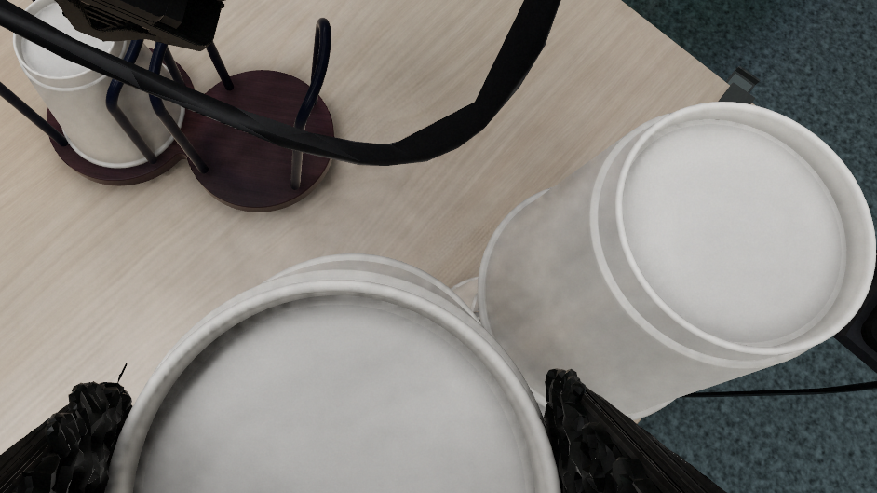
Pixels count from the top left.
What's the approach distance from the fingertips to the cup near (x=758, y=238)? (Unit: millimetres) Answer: 60 mm
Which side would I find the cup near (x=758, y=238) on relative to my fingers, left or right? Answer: right
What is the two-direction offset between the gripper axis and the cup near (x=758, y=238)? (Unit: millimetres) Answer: 97 mm to the right, then 11 mm down
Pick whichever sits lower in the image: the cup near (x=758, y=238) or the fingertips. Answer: the fingertips
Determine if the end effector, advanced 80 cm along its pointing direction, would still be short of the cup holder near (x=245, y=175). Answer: no
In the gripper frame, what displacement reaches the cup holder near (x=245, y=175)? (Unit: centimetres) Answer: 7 cm to the left, then 14 cm down, then 36 cm forward
